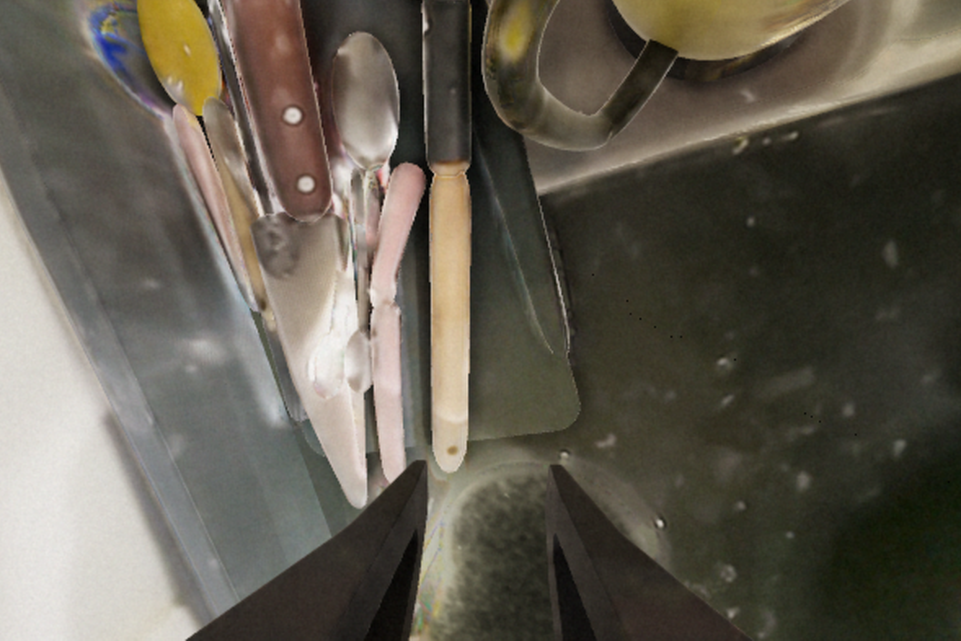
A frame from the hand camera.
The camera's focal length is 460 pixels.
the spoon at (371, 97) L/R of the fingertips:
left
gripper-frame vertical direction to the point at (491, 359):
down
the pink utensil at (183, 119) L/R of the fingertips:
left
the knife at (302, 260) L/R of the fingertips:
left
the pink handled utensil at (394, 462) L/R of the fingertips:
left
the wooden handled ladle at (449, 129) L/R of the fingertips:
left
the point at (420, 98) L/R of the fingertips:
left
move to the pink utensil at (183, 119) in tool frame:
6.1 in left; 3.1 in up; 6.4 in forward
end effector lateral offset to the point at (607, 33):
2.6 in right
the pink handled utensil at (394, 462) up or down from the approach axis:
down
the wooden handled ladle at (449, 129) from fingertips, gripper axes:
0.7 in left; 3.0 in up; 4.5 in forward
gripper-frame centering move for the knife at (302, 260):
3.6 in left; 0.7 in up
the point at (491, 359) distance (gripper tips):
4.7 in
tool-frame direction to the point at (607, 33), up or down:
up
